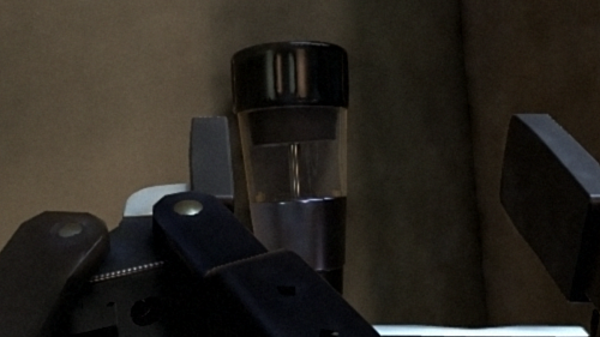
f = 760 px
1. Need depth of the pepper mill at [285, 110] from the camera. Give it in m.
about 0.366m
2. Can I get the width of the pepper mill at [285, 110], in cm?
about 5.4cm
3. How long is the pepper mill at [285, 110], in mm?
about 76mm
